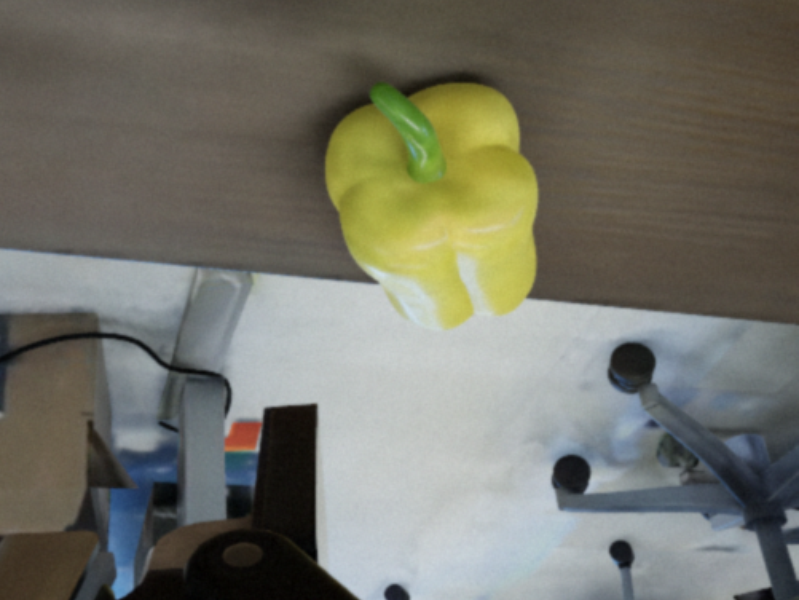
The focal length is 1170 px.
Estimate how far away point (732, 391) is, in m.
1.948
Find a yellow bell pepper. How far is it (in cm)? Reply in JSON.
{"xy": [439, 222], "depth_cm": 25.0}
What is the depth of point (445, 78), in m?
0.269
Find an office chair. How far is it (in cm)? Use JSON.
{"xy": [736, 500], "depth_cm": 191.7}
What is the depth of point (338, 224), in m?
0.315
